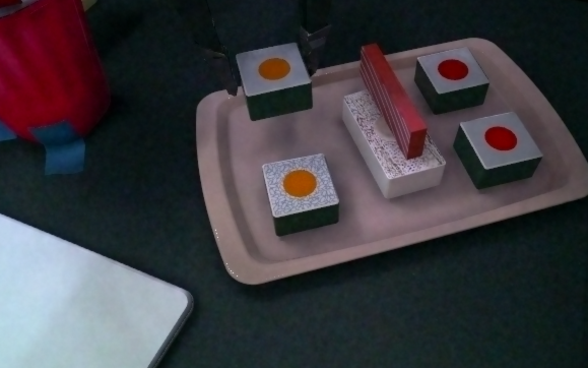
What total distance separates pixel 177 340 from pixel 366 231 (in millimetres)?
115

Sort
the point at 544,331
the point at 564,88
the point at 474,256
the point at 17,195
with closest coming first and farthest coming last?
the point at 544,331, the point at 474,256, the point at 17,195, the point at 564,88

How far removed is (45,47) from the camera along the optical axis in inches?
11.27

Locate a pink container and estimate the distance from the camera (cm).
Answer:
[26,92], 30.5 cm

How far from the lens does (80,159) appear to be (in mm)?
348

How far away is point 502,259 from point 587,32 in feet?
0.727

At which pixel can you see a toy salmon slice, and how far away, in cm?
(402, 126), 29.1 cm

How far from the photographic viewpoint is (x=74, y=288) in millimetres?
287

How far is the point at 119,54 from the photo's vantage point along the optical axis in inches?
16.04

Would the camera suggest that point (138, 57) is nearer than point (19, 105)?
No

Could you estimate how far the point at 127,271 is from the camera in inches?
11.46

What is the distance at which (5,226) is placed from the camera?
31.3cm

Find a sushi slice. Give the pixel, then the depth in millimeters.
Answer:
[461, 74], 337 millimeters

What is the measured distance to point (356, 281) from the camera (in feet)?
0.940

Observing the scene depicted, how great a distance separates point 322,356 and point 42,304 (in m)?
0.147

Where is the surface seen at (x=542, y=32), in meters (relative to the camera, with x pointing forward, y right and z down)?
(0.398, 0.192, -0.117)

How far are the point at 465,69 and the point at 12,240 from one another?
0.291 m

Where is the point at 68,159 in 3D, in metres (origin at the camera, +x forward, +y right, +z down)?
(0.349, -0.144, -0.016)

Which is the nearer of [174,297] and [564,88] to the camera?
[174,297]

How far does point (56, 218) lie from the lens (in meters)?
0.322

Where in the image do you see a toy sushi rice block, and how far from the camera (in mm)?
[404, 174], 294 mm
